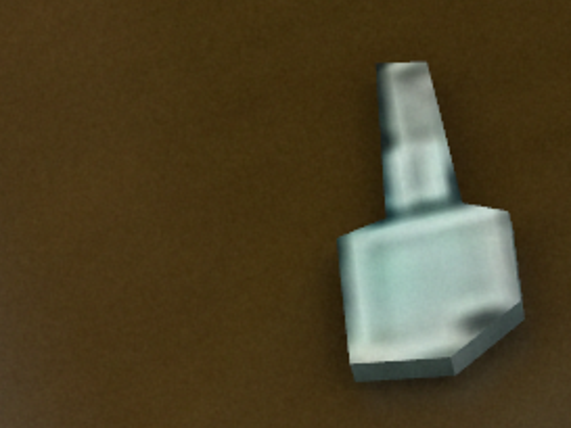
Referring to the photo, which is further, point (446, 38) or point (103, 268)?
point (446, 38)

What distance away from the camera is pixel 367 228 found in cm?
36.0

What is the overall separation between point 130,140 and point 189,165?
17mm

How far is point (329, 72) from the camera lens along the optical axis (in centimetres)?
41.7

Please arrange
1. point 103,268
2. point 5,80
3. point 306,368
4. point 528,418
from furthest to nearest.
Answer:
point 5,80
point 103,268
point 306,368
point 528,418

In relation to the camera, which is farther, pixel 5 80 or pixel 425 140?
pixel 5 80

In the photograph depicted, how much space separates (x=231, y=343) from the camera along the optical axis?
0.35 metres

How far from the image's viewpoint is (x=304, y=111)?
407mm

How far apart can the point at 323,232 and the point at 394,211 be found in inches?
0.52

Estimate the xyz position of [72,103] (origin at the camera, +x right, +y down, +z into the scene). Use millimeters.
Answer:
(-37, -19, 432)

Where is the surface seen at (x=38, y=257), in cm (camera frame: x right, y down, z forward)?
(-3.8, 0.7, 38.6)

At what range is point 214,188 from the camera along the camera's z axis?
391mm

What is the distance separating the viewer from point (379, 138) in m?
0.39

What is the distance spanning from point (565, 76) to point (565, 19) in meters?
0.02

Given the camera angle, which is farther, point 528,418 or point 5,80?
point 5,80

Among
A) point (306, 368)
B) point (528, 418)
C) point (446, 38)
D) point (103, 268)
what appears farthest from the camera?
point (446, 38)

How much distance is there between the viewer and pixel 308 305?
353 millimetres

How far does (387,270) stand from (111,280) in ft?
0.16

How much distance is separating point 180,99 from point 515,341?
0.11 m

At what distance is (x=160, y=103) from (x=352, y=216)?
0.06 metres

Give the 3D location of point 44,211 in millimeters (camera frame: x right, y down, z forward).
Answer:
(-38, 0, 399)

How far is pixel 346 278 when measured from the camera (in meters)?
0.35

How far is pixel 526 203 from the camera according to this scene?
36.3 centimetres
